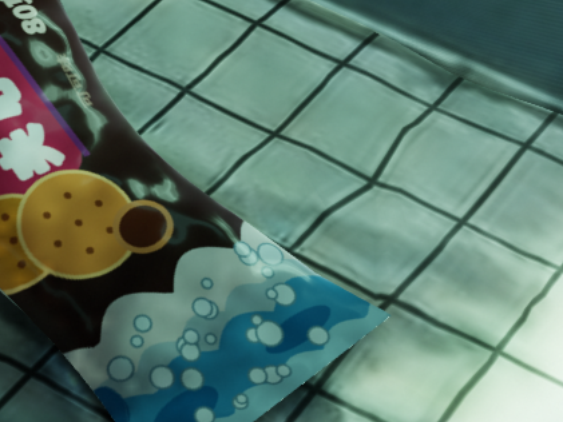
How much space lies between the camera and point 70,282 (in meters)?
0.639

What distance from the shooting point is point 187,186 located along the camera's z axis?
668mm

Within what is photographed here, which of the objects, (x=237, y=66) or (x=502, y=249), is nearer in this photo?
(x=502, y=249)

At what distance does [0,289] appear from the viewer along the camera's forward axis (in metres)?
0.648

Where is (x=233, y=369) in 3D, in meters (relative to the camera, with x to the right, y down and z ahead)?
(-0.015, 0.049, 0.632)

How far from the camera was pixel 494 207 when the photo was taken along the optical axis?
2.340ft

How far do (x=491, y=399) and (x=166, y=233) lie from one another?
11.5cm

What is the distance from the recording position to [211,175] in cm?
71.3

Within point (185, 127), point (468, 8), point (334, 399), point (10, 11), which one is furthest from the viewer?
point (468, 8)

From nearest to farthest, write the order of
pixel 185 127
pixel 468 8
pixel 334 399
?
pixel 334 399, pixel 185 127, pixel 468 8

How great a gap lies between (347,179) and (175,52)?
90 mm

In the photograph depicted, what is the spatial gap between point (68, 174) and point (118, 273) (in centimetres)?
3.9

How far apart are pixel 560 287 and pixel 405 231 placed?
5.6 cm

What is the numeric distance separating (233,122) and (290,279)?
103mm

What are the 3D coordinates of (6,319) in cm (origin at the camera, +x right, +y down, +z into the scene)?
(-8.8, 3.5, 65.7)

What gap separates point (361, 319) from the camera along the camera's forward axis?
2.113ft

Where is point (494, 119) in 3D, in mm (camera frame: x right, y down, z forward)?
(77, -33, 747)

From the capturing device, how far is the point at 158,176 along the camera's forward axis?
665mm

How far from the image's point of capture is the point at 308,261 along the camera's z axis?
0.686 meters

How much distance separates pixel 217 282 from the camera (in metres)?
0.643

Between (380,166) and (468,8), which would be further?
(468,8)

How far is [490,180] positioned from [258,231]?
101mm

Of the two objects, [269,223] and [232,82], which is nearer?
[269,223]
